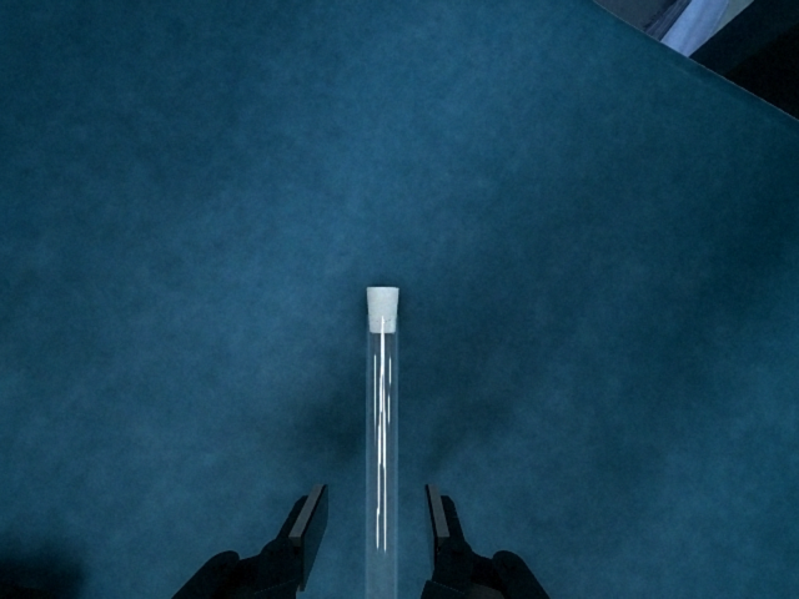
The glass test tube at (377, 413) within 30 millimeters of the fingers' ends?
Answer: no
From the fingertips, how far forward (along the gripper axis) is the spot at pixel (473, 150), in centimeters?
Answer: roughly 3.3 centimeters
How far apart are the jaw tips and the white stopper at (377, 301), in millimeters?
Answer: roughly 110 millimeters
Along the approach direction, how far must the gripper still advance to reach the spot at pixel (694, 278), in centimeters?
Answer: roughly 3.4 centimeters
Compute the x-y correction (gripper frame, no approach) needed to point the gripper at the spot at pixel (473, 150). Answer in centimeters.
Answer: right 6.2 centimeters, then up 21.0 centimeters
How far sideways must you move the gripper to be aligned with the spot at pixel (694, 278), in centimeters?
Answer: right 20.9 centimeters
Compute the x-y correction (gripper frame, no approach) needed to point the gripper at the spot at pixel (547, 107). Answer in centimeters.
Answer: right 11.2 centimeters, then up 23.9 centimeters
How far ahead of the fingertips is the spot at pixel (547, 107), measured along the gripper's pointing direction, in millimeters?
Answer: roughly 33 millimeters
